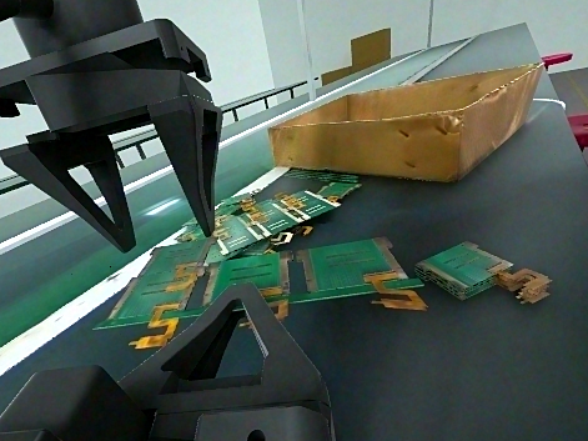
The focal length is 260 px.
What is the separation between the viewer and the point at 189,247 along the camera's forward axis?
18.5 cm

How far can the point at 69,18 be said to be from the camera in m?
0.109

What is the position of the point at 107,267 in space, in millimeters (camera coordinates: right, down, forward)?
(-284, 75, 359)

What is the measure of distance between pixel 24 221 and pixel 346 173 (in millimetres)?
900

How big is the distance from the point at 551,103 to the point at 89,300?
2.802 feet

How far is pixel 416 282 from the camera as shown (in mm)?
122

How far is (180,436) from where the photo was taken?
0.054m

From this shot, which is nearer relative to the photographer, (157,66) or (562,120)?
(157,66)

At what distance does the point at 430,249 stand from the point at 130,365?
286mm

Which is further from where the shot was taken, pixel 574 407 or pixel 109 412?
pixel 574 407

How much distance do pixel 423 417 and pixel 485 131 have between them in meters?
0.379

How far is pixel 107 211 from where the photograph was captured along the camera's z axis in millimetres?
617

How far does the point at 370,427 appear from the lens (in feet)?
0.444

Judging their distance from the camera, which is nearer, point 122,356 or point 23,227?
point 122,356

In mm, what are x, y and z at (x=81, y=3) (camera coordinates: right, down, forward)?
(-89, -89, 110)

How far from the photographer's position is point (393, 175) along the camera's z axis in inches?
16.68

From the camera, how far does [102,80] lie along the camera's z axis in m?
0.113
